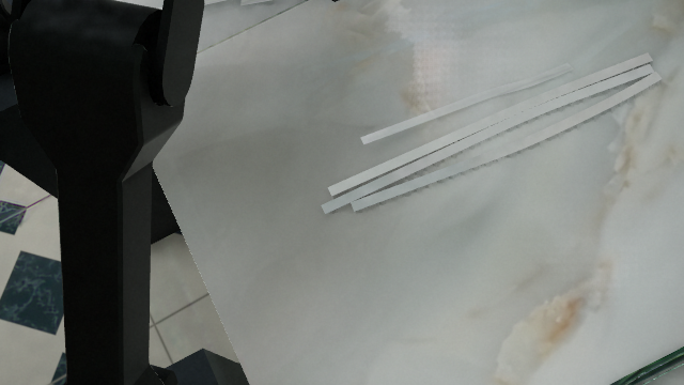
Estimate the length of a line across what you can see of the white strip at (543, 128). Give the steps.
True span: about 32.2 cm
Edge pixels: (353, 211), (662, 78)
Span in the image = sqrt((662 - 353)^2 + (211 - 78)^2) = 336 px
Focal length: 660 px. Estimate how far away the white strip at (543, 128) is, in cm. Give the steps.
Distance from the camera = focal length * true span / span in the image = 660 * 32.2 / 336 = 63.3 cm
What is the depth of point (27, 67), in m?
0.314
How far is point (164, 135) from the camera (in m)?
0.348
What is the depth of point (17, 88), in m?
0.322
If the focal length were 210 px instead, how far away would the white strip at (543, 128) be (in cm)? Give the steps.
Distance from the camera = focal length * true span / span in the image = 210 * 32.2 / 336 = 20.1 cm
